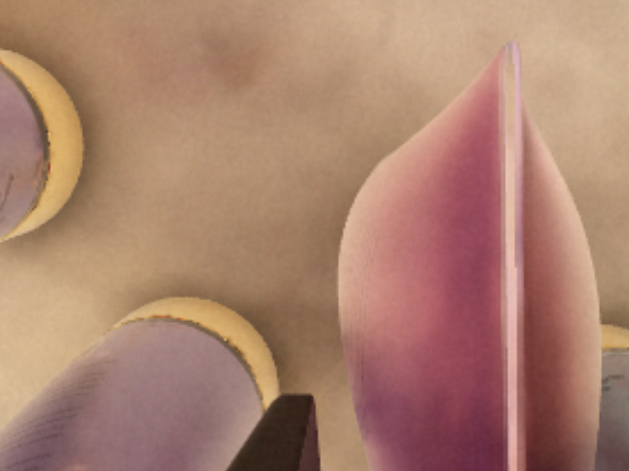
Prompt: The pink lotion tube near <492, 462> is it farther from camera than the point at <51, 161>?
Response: nope

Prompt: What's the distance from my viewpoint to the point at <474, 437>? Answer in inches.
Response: It's roughly 3.6 inches from the lens.

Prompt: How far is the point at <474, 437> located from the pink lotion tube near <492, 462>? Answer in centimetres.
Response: About 0.3 centimetres.

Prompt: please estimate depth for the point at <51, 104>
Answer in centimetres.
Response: About 26.6 centimetres from the camera.

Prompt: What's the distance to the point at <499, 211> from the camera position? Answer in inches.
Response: About 3.3 inches.

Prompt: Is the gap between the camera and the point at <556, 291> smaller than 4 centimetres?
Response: nope

